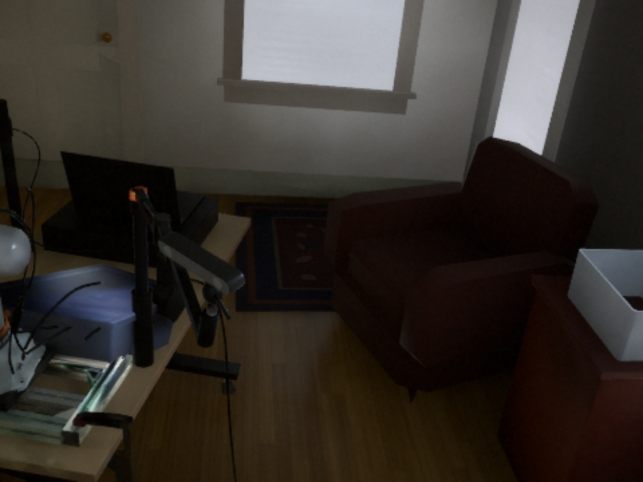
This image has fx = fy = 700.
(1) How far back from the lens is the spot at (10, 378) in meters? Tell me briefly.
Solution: About 1.54m from the camera.
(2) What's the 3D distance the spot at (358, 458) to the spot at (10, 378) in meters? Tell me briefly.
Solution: I get 1.35m.
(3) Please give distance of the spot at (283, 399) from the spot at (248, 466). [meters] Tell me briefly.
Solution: Best guess: 0.37m.
